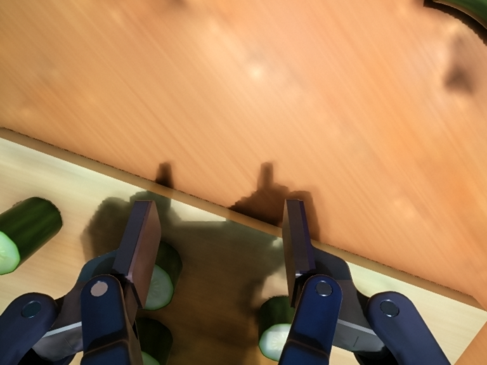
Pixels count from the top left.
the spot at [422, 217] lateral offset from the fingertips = 123 mm right
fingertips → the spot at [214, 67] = 88 mm
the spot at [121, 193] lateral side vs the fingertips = left
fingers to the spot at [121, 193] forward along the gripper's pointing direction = 43 mm
